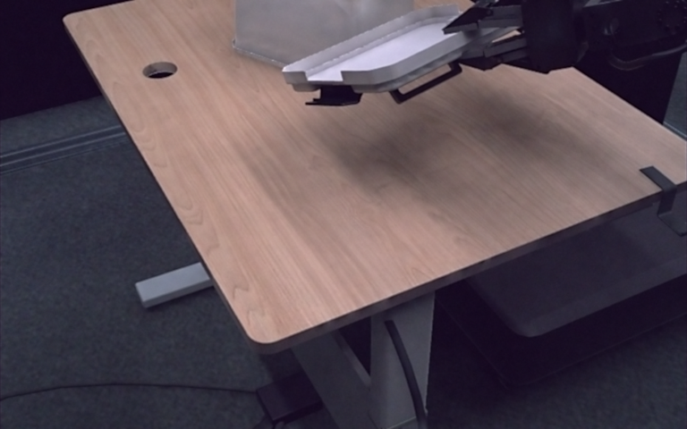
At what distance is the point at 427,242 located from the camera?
85.9cm

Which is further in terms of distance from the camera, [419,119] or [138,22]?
[138,22]

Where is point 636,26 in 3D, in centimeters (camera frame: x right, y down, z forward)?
(25.9, -16.6, 72.0)

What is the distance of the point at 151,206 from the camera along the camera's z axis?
1.948 metres

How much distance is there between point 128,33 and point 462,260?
2.267 feet

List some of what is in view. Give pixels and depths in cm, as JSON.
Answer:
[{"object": "white box lid", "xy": [417, 45], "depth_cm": 93.5}]

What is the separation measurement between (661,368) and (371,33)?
0.921 m

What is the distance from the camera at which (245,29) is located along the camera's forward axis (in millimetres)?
1164

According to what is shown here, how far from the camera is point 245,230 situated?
879 millimetres

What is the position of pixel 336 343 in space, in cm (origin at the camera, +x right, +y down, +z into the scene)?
(-0.9, 17.0, 107.2)

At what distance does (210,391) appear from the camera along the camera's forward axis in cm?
150.5

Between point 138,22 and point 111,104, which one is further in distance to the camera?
point 138,22

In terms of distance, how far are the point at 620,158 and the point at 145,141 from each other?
22.78 inches

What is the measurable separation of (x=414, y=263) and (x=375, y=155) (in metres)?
0.195

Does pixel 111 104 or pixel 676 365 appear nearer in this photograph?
pixel 111 104

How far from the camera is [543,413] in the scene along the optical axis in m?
1.448

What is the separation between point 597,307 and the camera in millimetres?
1342

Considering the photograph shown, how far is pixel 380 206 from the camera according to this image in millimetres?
908
